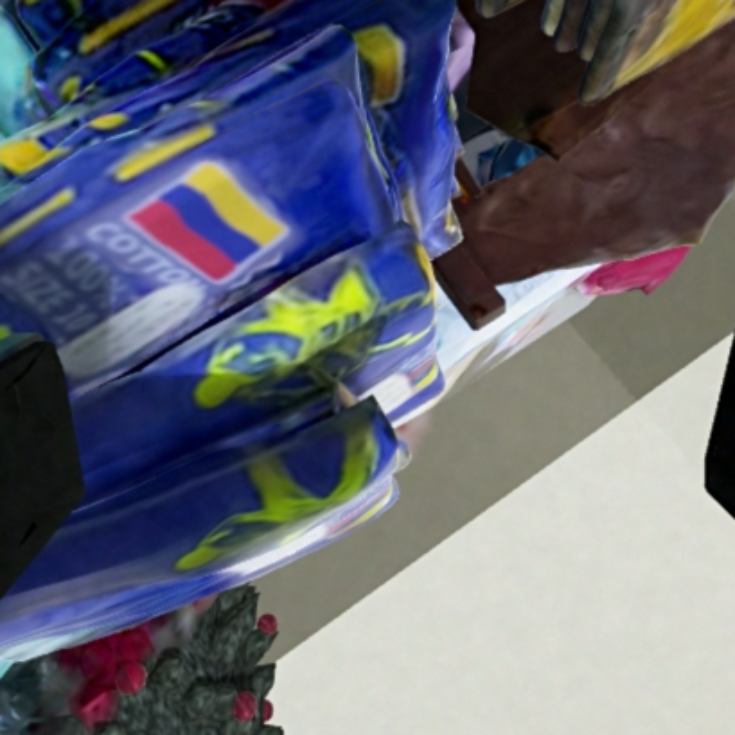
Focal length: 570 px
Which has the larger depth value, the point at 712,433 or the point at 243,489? The point at 243,489.
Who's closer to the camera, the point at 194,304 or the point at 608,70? The point at 194,304.
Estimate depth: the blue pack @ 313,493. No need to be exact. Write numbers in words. Seventeen centimetres.
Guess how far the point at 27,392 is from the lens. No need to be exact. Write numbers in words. Seven centimetres.
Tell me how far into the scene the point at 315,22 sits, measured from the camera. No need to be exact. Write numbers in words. Twenty centimetres.
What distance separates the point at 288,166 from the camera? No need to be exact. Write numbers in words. Sixteen centimetres.
